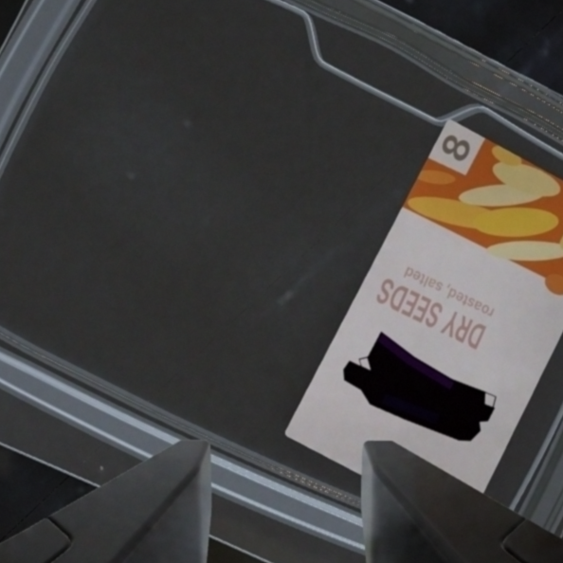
(1) How far is the point at column 512, row 415 from where the picture was taken?
Solution: About 21.3 cm from the camera.
(2) How far is the point at column 153, row 471 from where the picture was taken?
Solution: About 10.0 cm from the camera.
(3) How far is the point at column 473, row 405 from where the picture was taken?
Solution: About 21.2 cm from the camera.
(4) How far is the point at column 420, row 488 from where the picture was taken?
Solution: About 9.3 cm from the camera.
(5) How far is the point at column 493, row 169 from where the picture was taken?
Solution: About 21.4 cm from the camera.
(6) How far is the point at column 367, row 547 from where the picture was taken?
Solution: About 10.9 cm from the camera.
